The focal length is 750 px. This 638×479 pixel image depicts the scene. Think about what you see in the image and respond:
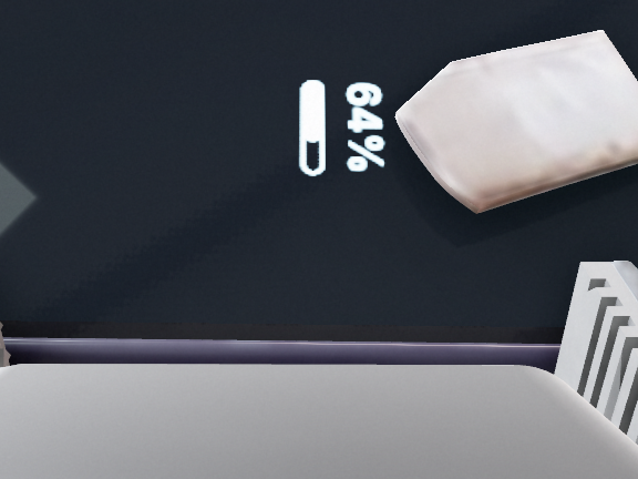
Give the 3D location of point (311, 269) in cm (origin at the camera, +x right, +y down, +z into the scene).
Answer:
(-0.1, 0.5, 11.6)

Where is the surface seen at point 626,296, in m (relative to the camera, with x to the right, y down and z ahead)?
(0.038, 0.007, 0.094)

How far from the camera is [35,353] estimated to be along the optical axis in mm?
108

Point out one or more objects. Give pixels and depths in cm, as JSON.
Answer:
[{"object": "small flat scrap", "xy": [528, 139], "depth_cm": 11.7}]

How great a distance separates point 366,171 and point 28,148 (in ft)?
0.184

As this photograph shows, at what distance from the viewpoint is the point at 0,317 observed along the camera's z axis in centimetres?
11.1

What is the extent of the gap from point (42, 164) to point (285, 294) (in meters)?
0.046

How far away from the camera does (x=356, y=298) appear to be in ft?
0.374

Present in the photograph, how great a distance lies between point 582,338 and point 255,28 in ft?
0.251

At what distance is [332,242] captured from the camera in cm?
11.8

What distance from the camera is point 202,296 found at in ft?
0.372

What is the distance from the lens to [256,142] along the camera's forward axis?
0.124 metres

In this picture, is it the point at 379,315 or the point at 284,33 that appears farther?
the point at 284,33

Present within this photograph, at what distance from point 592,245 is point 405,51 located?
0.151ft

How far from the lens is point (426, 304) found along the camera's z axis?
4.50 inches

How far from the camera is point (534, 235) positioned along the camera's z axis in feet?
0.392

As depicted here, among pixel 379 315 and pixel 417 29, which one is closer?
pixel 379 315
